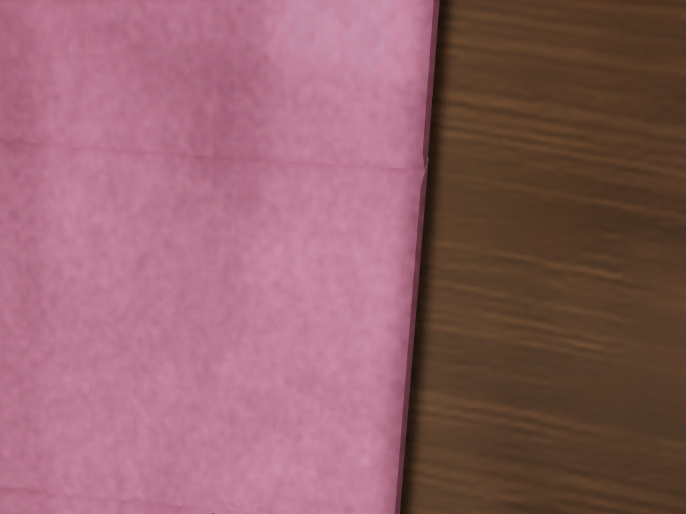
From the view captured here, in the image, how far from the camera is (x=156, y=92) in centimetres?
14.9

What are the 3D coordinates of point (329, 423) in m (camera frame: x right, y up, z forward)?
(-0.003, -0.036, 0.159)

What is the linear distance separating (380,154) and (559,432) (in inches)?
2.80

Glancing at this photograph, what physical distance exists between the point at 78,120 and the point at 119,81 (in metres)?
0.012

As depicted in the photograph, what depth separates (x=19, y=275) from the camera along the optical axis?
15.7 centimetres

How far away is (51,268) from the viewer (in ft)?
0.513

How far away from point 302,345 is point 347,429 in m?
0.021

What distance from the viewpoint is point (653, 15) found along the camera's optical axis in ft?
0.475

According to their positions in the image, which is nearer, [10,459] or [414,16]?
[414,16]

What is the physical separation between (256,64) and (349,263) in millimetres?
44

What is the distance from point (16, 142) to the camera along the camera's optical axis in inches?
6.04

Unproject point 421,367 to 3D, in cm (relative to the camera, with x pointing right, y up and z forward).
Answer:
(1.7, -2.4, 16.0)

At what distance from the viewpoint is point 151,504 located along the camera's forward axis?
0.165 meters

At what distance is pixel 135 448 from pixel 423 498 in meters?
0.064

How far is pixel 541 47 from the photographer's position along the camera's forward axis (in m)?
0.147

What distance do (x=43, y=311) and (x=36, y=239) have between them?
16 mm

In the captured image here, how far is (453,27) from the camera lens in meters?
0.148

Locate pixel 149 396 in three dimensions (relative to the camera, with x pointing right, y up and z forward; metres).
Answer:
(-0.042, -0.030, 0.160)

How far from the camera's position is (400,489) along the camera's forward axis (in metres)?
0.162
